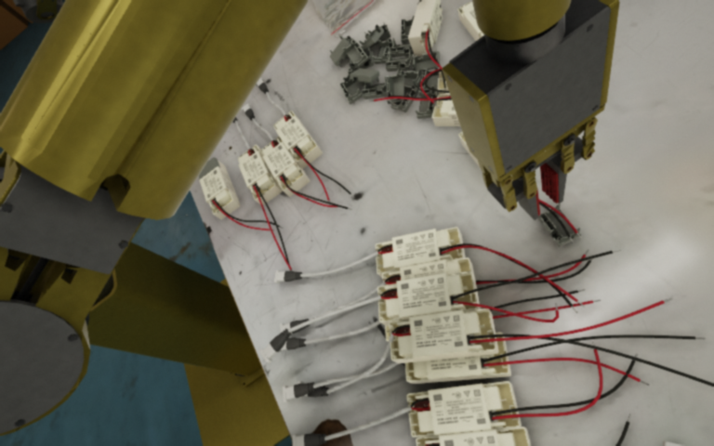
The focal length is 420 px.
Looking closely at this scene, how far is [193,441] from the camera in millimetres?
1413

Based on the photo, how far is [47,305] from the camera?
170mm

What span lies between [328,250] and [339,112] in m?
0.237

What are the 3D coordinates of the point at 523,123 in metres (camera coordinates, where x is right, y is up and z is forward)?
(0.108, 0.064, 0.272)

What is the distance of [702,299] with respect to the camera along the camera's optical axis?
0.384 m

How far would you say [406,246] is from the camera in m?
0.494

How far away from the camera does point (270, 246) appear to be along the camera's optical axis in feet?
2.015

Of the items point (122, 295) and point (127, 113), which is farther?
point (122, 295)

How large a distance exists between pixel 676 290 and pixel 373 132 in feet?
1.348

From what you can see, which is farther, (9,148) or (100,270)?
(100,270)

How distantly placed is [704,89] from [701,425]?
0.346 metres

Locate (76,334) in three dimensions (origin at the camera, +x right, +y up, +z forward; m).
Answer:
(-0.121, -0.048, 0.182)

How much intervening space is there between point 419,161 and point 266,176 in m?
0.233

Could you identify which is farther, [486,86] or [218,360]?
[218,360]

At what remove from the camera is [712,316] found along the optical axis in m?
0.376

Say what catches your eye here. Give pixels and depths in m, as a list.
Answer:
- gray clip-on cover (352, 89): 0.680 m

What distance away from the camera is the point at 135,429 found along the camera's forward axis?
1528mm

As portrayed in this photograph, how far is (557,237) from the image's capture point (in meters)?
0.457
